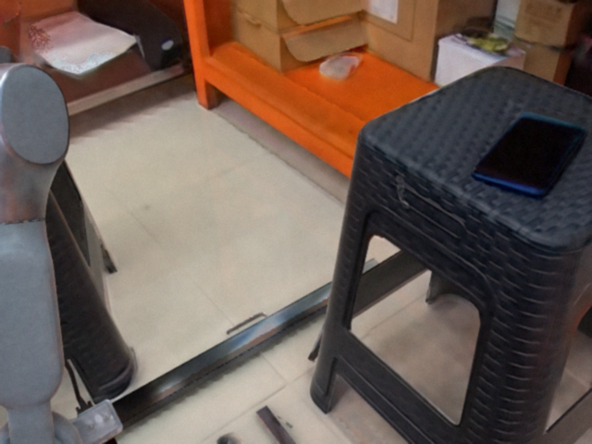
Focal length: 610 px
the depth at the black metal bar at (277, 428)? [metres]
0.95
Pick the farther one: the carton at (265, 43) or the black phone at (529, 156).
carton
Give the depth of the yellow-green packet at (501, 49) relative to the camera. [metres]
1.37
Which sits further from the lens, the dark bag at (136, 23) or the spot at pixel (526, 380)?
dark bag at (136, 23)
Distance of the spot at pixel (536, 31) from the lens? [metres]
1.38
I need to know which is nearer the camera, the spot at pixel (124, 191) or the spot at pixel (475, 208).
spot at pixel (475, 208)
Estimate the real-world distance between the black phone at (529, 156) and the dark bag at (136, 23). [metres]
1.54
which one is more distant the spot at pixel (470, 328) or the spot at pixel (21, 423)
spot at pixel (470, 328)
